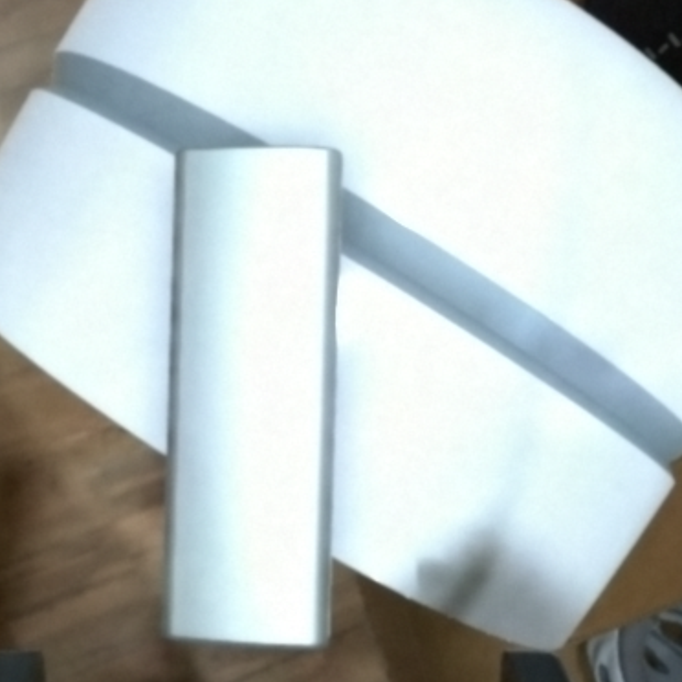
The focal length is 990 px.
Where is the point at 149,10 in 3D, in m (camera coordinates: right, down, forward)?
(-0.041, -0.070, 0.213)

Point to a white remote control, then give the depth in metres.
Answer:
[246, 327], 0.180 metres

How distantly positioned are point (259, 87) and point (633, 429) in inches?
4.24

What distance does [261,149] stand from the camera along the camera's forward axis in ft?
0.595

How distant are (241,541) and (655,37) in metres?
1.088

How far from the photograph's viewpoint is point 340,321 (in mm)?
188

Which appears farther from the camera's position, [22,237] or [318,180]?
[22,237]

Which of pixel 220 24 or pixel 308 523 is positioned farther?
pixel 220 24

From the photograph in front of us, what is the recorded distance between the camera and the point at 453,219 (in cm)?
18.9

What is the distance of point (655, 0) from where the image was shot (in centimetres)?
112.8

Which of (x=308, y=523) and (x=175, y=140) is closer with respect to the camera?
(x=308, y=523)

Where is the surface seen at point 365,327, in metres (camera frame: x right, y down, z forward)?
(0.005, -0.003, 0.188)

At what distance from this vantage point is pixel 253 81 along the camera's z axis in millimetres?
194

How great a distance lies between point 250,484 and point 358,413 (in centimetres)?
2.5

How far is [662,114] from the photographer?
0.652ft

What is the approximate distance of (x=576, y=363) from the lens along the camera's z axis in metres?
0.202

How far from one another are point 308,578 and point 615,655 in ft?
2.242

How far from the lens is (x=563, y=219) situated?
19.3 centimetres
